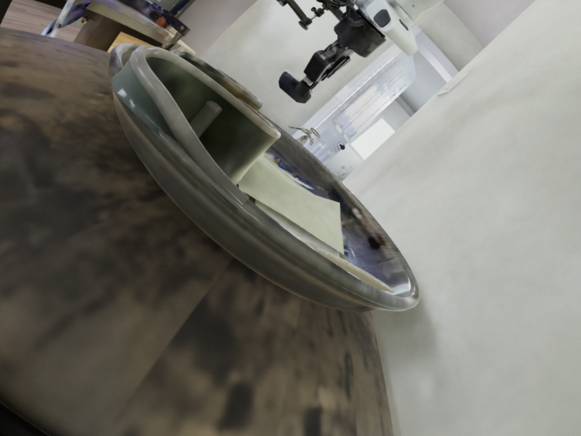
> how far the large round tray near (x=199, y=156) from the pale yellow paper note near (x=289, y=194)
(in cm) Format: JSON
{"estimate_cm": 15.6}
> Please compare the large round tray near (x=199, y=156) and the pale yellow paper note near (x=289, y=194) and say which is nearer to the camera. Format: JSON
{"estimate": "large round tray"}
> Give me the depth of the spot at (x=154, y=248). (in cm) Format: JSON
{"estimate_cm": 9.3}
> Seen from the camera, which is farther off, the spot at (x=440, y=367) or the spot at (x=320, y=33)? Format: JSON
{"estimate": "spot at (x=320, y=33)"}
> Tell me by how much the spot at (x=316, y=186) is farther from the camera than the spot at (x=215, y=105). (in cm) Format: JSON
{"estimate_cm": 18.6}
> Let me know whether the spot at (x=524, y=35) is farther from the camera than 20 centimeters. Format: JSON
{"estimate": true}
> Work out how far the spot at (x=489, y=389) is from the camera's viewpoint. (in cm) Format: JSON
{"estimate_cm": 9.5}
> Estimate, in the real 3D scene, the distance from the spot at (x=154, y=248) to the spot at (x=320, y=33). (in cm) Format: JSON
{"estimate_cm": 227.7}
